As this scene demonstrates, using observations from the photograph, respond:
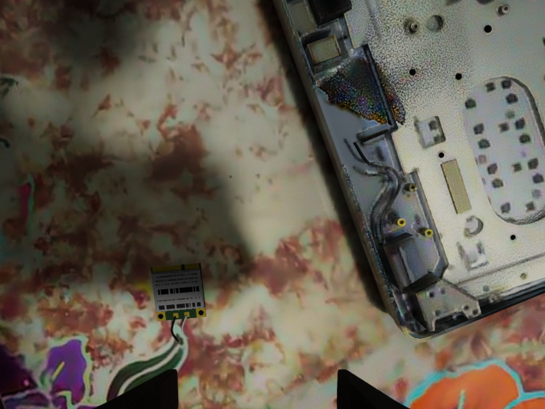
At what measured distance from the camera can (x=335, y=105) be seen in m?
0.148

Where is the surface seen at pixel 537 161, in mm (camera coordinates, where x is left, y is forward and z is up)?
(-123, 150, 20)

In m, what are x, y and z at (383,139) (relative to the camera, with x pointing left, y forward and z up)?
(-0.052, 0.150, 0.030)

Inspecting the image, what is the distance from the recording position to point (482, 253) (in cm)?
15.0

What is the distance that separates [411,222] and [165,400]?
0.408 ft

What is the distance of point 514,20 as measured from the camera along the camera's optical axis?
14.2 centimetres

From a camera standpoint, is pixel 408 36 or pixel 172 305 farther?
pixel 172 305

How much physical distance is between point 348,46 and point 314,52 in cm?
1.9

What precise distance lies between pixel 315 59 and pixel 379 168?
0.055 meters

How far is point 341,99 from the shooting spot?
148mm

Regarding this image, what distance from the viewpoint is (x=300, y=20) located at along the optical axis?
14.5 centimetres

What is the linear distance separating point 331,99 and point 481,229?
3.64 inches

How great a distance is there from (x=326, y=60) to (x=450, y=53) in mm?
55

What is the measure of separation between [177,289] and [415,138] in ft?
0.461

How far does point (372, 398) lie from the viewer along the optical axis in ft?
0.250

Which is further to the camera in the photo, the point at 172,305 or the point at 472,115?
the point at 172,305

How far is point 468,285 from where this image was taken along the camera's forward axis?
0.496 ft

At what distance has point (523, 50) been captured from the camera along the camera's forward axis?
143mm

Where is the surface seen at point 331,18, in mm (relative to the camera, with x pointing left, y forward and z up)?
(-26, 143, 83)

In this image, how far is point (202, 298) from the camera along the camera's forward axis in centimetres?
17.2
